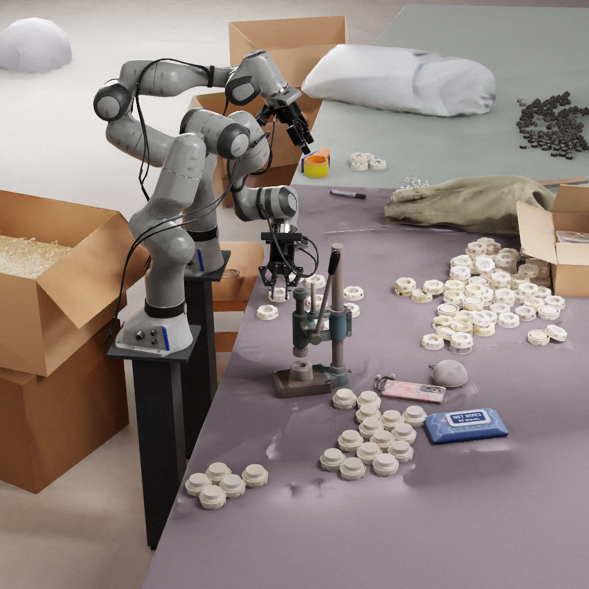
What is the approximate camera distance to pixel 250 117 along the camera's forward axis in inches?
153.41

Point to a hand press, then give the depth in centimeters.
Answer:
(302, 322), 369.8 centimeters

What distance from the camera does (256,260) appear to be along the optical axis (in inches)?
198.32

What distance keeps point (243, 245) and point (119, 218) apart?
631 millimetres

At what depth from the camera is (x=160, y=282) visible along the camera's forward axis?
3864 mm

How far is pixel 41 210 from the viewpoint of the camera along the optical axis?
480.4cm

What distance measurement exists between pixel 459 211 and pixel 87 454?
1.529 m

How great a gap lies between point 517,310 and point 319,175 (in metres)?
1.228

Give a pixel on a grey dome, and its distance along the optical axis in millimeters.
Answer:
(441, 372), 3791 millimeters

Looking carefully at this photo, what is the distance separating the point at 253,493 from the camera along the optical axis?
3.391 meters

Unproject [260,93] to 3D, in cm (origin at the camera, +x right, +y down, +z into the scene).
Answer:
(-10.3, -60.7, 417.0)

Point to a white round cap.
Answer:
(235, 482)

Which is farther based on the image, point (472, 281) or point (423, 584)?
point (472, 281)

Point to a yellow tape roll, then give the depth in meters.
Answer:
[316, 165], 5.090 meters

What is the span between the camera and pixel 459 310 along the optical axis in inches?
164.79

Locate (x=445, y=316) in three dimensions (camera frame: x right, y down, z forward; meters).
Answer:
(0.450, 0.066, 4.117)

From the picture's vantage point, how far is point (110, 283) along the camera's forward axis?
4469 mm

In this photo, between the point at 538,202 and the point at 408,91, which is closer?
the point at 538,202

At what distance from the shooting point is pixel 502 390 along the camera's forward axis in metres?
3.785

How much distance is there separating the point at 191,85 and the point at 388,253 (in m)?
0.855
